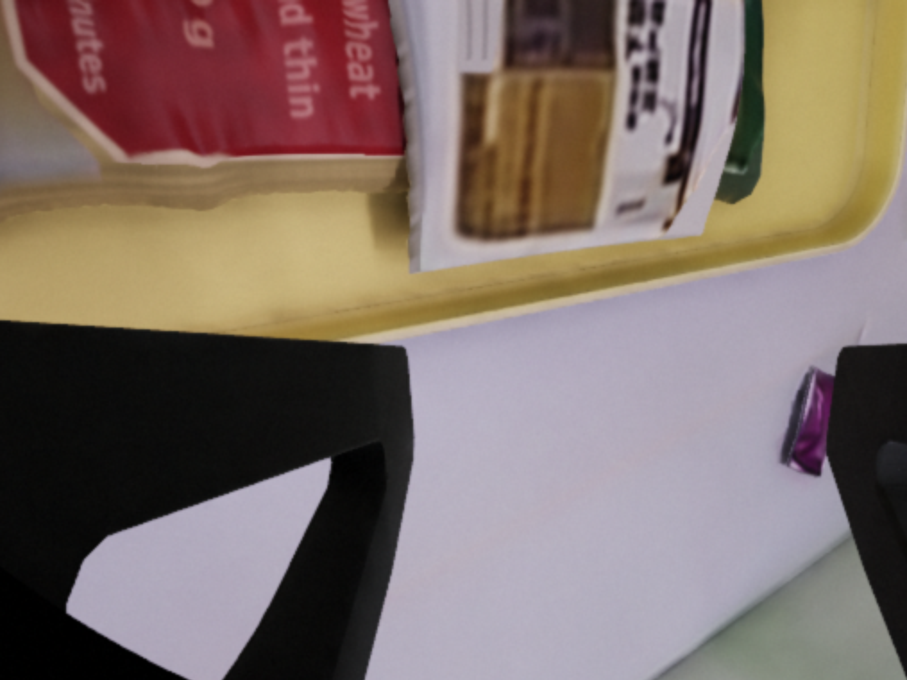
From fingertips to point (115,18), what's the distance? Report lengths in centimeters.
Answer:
17
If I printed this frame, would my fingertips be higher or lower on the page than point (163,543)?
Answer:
Higher.
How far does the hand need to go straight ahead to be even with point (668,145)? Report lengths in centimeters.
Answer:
20
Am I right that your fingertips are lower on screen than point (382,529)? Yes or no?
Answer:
No.
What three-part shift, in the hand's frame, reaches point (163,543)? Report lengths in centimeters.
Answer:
left: 14; down: 12; forward: 14
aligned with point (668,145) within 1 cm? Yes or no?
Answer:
No.
